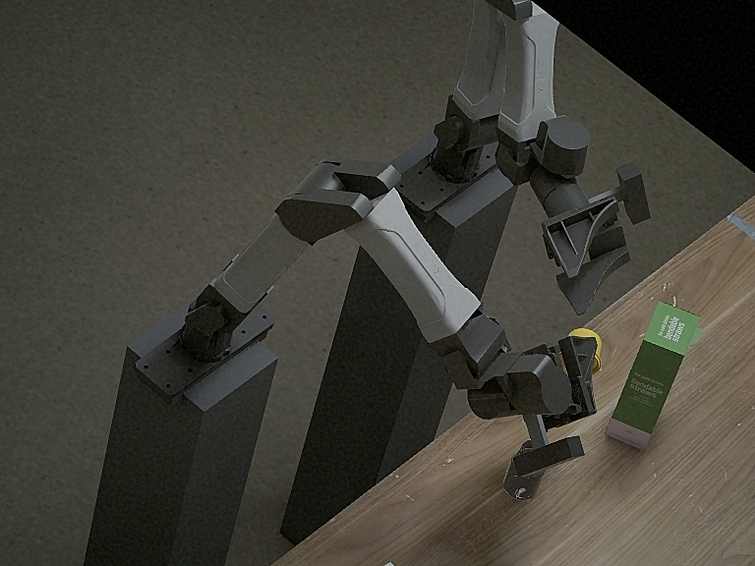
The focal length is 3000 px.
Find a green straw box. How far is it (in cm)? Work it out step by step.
Pixel: (626, 421)
Edges: (632, 367), (673, 384)
Span in pixels = √((673 − 632)² + (384 − 367)²) = 44 px
Real span ≈ 5.6 cm
Depth = focal length × real span ÷ span in pixels = 3000 × 5.6 ÷ 44 = 381.8 cm
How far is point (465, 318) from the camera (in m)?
3.570
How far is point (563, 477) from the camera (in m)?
3.868
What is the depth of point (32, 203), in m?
5.168
